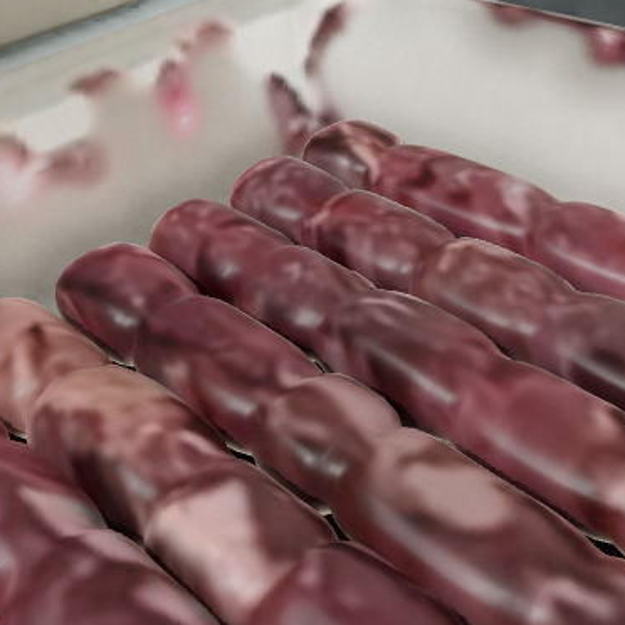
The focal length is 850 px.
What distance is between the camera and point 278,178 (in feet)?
0.634

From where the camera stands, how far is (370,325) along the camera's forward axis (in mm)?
152

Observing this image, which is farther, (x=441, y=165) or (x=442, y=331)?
(x=441, y=165)

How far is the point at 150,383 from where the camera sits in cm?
15.0

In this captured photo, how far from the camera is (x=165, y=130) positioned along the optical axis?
20.1cm

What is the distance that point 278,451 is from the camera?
13.6 centimetres

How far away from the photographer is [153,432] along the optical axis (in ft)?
0.449

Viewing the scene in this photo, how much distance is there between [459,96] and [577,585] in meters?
0.124

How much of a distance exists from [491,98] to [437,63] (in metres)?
0.017

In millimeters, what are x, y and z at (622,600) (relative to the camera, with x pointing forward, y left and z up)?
(108, -39, -36)

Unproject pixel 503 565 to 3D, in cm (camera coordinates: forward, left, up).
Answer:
(11.5, -2.6, -3.4)

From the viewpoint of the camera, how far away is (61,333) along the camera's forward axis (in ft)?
0.519

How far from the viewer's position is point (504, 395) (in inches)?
5.38

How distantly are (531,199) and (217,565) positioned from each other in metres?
0.103

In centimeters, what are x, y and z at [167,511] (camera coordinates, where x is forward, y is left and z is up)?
(12.7, 2.1, -2.9)

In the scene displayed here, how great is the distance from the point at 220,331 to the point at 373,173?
0.211 ft

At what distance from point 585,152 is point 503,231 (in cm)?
2.7

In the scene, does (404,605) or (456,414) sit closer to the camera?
(404,605)

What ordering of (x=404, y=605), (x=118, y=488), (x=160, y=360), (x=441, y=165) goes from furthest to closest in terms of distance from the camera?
(x=441, y=165) > (x=160, y=360) > (x=118, y=488) > (x=404, y=605)

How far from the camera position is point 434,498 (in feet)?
0.403

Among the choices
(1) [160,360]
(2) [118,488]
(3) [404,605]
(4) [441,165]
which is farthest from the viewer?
(4) [441,165]

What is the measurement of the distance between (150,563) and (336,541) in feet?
0.086
